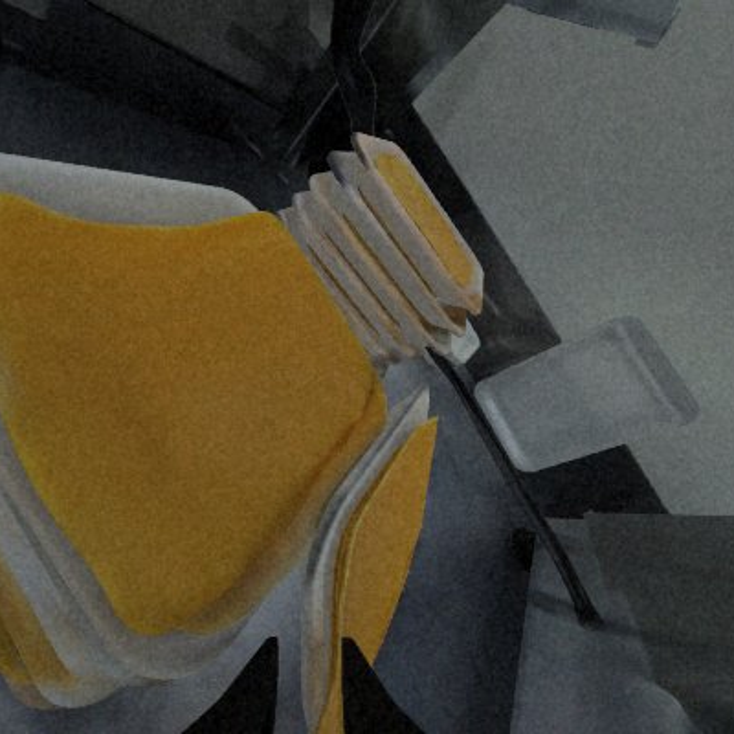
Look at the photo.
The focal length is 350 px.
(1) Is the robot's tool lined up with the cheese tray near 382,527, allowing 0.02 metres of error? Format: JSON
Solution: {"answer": false}
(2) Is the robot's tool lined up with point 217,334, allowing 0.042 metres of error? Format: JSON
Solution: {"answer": false}
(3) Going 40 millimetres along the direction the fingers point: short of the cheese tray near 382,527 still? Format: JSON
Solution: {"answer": true}
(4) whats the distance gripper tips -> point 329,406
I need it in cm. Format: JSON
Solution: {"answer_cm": 7.9}
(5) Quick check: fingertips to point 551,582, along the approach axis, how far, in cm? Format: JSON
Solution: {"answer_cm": 17.8}
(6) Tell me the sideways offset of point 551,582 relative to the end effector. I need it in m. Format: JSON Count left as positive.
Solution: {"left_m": -0.191}
